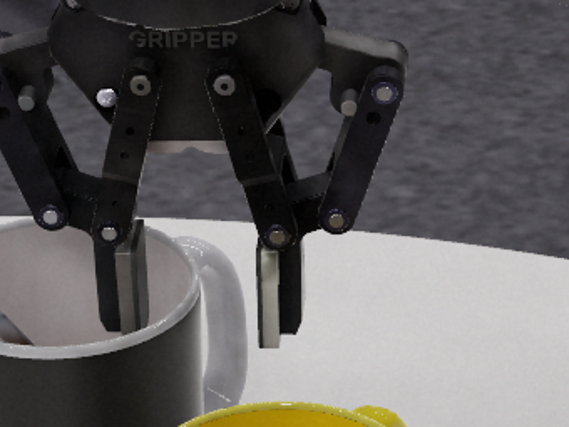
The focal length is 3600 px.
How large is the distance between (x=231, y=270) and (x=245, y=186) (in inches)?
3.86

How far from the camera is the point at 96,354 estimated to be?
1.106 meters

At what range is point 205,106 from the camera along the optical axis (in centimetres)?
109.5

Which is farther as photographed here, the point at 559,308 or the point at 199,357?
the point at 559,308

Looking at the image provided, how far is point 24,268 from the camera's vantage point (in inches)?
46.58

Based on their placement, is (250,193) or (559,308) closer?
(250,193)

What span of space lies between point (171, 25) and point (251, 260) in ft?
1.036

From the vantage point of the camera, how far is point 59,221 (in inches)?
43.95

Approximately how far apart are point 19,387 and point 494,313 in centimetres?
26.4

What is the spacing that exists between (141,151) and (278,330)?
3.09 inches

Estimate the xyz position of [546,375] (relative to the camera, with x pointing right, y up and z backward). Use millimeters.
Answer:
(93, -58, -1282)

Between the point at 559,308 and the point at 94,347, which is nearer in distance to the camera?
the point at 94,347

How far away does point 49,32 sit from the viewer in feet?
3.582

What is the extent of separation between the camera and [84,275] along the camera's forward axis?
1187 millimetres

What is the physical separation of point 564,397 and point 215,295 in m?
0.140

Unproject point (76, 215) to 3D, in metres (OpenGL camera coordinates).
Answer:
(-0.065, -0.001, -1.122)

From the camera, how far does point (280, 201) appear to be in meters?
1.107

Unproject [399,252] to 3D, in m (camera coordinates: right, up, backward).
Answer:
(0.043, -0.015, -1.364)

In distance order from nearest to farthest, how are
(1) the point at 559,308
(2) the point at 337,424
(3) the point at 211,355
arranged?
(2) the point at 337,424
(3) the point at 211,355
(1) the point at 559,308

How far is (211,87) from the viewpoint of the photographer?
1.082m

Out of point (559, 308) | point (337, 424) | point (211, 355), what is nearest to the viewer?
point (337, 424)

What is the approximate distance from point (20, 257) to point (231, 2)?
0.165 meters

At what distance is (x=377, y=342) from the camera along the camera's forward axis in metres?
1.305
